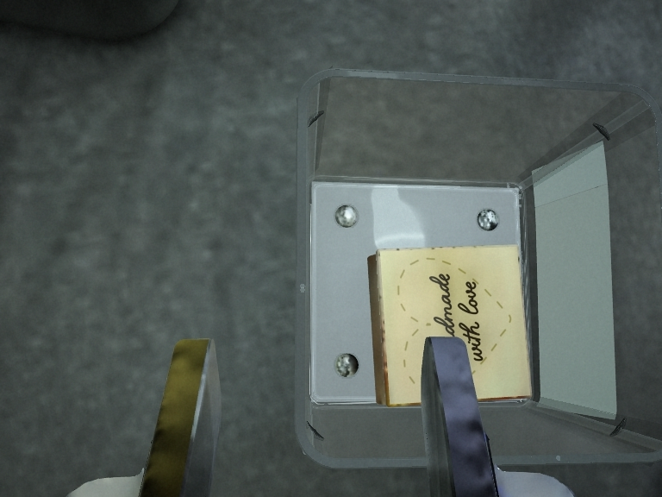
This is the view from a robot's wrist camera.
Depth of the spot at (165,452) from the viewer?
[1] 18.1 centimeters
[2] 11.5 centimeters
[2] 11.5 centimeters
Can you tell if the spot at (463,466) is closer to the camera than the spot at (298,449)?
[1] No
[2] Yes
[2] Yes
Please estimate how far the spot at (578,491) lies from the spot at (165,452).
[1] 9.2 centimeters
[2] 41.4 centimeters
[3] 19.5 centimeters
[3] 19.5 centimeters
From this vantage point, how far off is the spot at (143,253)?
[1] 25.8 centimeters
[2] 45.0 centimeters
[1] 25.8 centimeters
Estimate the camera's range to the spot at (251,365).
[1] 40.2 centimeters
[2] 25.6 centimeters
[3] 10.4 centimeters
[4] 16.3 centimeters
[2] 25.6 centimeters
